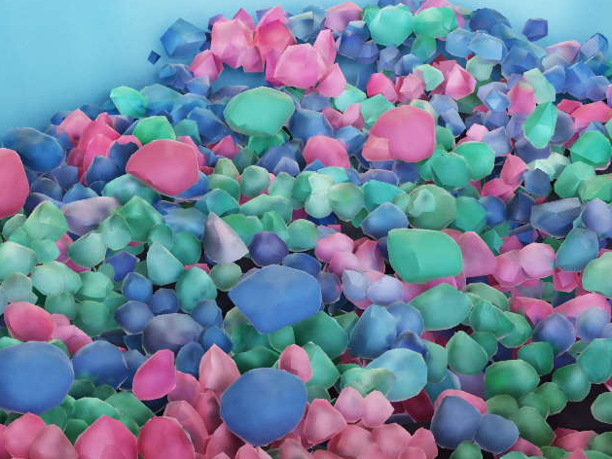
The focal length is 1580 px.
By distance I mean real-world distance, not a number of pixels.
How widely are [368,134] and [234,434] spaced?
0.072m

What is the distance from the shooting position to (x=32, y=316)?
0.200 metres

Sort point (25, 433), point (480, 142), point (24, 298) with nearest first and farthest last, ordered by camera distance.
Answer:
point (25, 433) → point (24, 298) → point (480, 142)

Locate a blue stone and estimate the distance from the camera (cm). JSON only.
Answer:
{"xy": [33, 366], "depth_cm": 17.6}

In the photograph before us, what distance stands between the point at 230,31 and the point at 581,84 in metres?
0.057

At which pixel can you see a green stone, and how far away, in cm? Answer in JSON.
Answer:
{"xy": [259, 104], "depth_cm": 23.6}

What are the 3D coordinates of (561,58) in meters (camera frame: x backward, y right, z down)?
(-0.248, 0.041, -0.027)

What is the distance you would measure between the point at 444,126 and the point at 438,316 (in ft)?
0.150

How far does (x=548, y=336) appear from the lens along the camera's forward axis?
208mm

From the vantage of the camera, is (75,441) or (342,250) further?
(342,250)

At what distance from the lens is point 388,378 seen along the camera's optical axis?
19.4cm

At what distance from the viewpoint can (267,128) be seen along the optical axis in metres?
0.236

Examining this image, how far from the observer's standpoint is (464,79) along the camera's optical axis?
0.246 metres

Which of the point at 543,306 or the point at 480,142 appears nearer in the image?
the point at 543,306

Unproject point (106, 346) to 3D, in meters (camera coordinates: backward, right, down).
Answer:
(-0.195, -0.024, 0.014)

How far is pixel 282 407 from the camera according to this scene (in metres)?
0.180

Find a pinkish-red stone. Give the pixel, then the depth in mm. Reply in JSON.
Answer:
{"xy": [156, 164], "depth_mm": 219}

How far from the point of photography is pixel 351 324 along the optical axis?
21.0 cm

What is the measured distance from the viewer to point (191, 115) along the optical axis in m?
0.242
